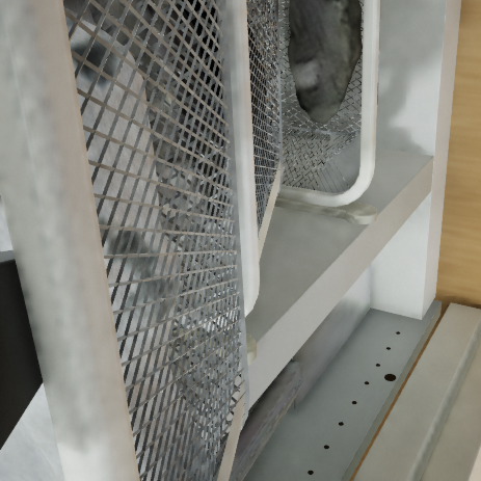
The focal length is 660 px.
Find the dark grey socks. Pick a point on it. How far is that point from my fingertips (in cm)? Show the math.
Where the fingertips would meet: pixel (329, 261), depth ≈ 11.8 cm
Dark grey socks: pixel (321, 82), depth ≈ 55.3 cm
Ahead = object depth − fingertip depth = 55.3 − 11.8 = 43.5 cm
Right of the fingertips ≈ -0.9 cm
Down from the fingertips ≈ -13.1 cm
Distance = √(ahead² + right² + down²) = √(43.5² + (-0.9)² + (-13.1)²) = 45.4 cm
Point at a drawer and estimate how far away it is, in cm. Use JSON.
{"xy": [239, 63], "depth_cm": 29.2}
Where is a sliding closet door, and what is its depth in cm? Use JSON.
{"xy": [471, 430], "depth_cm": 59.6}
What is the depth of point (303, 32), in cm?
54.6
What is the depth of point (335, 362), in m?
0.684
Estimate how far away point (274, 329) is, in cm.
39.1
